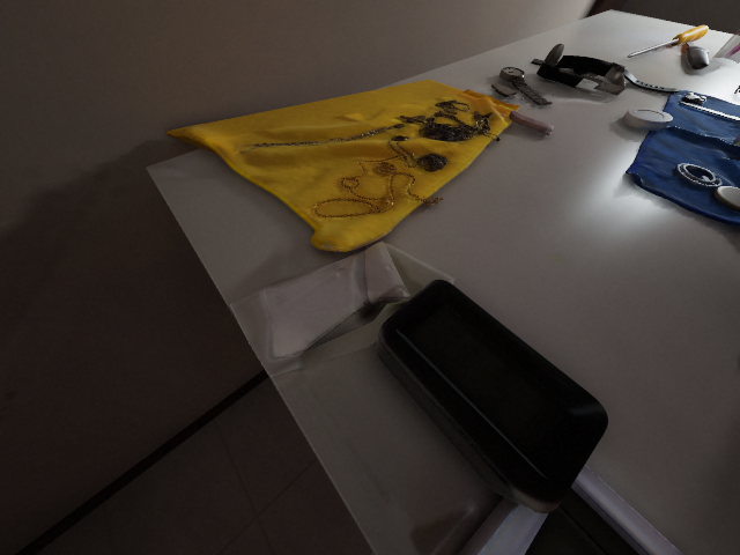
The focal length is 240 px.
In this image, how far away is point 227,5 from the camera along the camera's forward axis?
9.43 inches

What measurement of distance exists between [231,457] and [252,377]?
0.822 ft

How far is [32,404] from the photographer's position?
0.381 metres

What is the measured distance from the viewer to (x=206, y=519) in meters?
0.707

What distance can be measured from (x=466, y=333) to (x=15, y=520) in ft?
3.551

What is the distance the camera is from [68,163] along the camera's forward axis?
240 mm

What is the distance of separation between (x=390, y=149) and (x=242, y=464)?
3.350 feet

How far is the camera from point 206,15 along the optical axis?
9.26 inches

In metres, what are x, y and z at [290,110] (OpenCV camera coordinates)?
(-0.100, -0.211, 0.298)

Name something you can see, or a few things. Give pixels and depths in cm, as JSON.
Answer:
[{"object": "blue cloth", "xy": [687, 134], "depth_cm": 29.2}, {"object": "clear plastic bag", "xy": [332, 301], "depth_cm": 16.2}, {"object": "gold necklace", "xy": [383, 168], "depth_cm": 23.5}, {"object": "black rectangular box", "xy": [494, 396], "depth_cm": 11.1}, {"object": "yellow cloth", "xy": [306, 177], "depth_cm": 22.8}, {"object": "round lid", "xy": [655, 123], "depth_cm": 29.2}]

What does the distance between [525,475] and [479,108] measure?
0.385 meters

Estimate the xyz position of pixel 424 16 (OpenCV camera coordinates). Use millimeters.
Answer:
(90, -426, 384)

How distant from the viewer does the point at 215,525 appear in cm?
70.1

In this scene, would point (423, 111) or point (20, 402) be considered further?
point (20, 402)

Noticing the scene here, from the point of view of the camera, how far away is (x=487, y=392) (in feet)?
0.366

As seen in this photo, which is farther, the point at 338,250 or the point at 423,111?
the point at 423,111

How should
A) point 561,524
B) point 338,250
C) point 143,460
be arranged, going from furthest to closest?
point 143,460 > point 338,250 > point 561,524

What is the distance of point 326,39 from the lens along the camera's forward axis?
316mm
